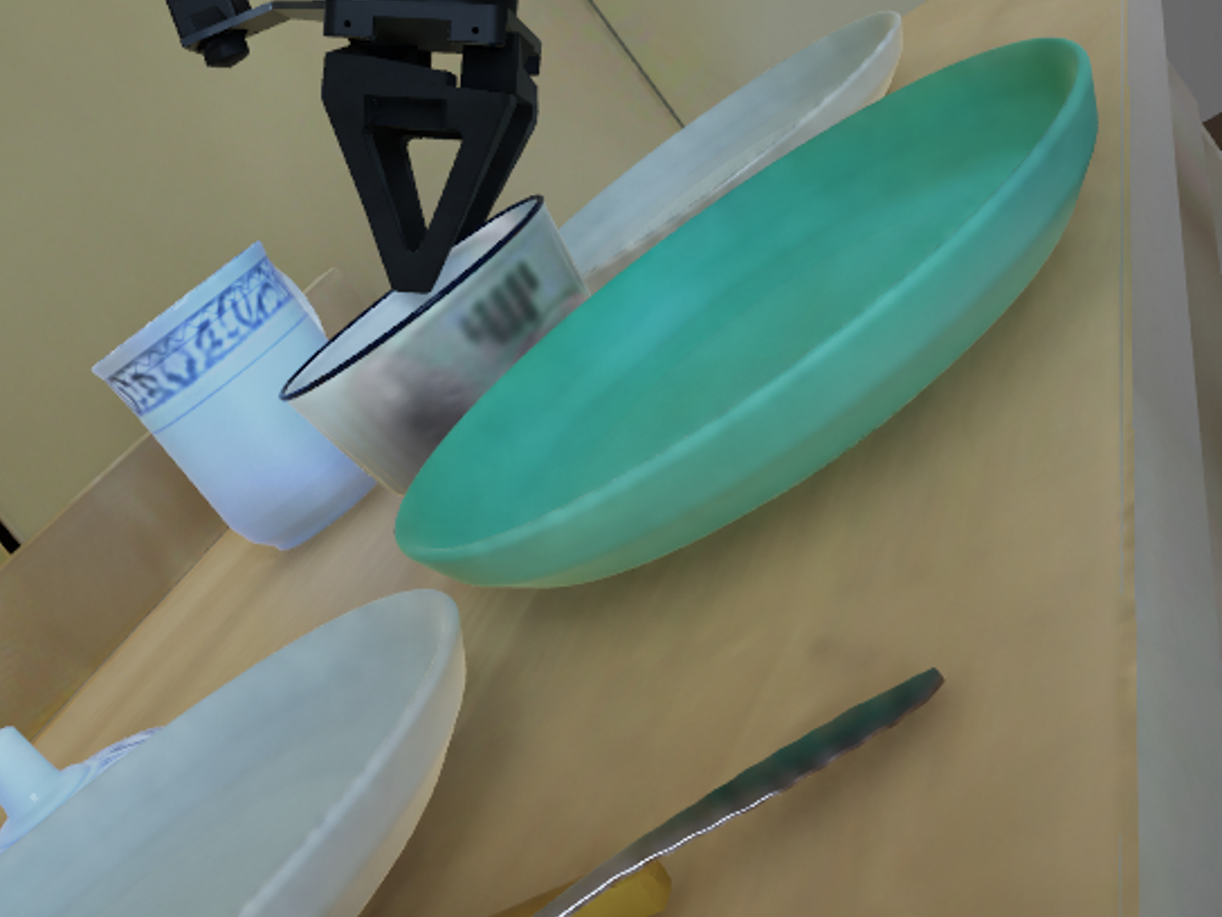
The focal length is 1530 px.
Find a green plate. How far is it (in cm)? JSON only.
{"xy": [684, 378], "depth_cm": 41.8}
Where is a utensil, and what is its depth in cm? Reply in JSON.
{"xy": [724, 799], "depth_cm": 20.6}
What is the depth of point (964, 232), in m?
0.282
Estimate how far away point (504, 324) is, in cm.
47.8
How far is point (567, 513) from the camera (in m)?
0.294
